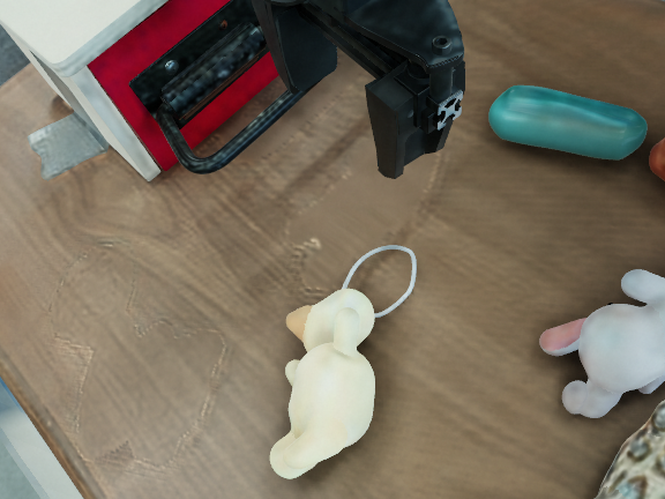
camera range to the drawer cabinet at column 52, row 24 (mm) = 304
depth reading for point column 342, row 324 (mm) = 265
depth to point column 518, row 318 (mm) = 288
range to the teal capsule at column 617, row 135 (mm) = 299
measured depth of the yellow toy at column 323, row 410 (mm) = 253
